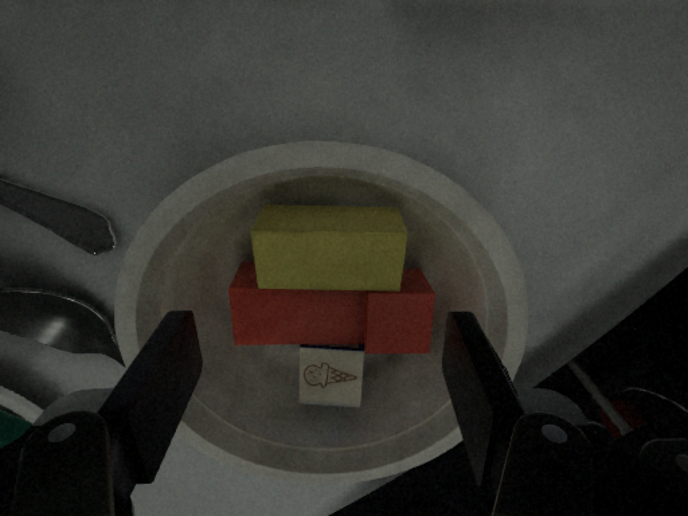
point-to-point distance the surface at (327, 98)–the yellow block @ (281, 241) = 2.6 inches
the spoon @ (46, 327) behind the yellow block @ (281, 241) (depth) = 2.3 inches
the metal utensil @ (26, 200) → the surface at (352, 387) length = 6.9 inches
